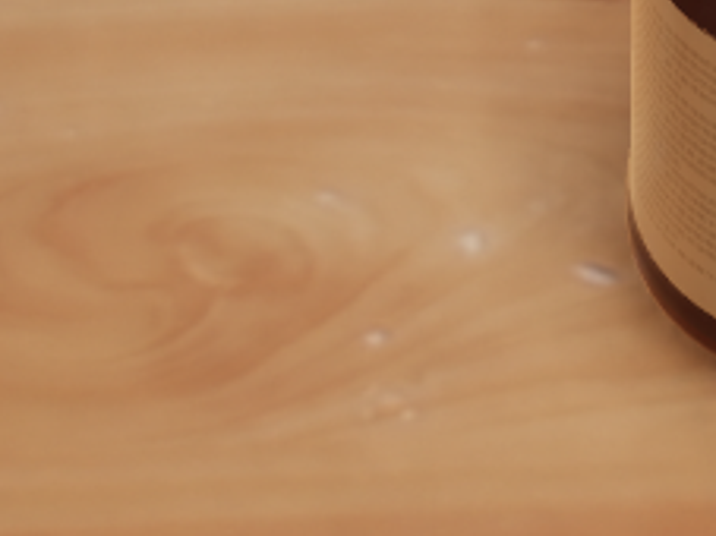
i need the depth for pixel <455, 272>
(Unit: cm) Roughly is fine. 62
How far apart, point to point, are pixel <566, 405> and pixel <667, 55>? (Unit: cm) Roughly is fine. 5
How far apart are pixel <326, 162> and pixel <676, 64> in real space, point to point? (Unit: cm) Roughly is fine. 7
how far away is pixel <667, 55> from the camera in this shot
(Unit: cm) Roughly is fine. 57
What depth would a depth sensor at the camera report for pixel <676, 64>? (Unit: cm) Roughly is fine. 57
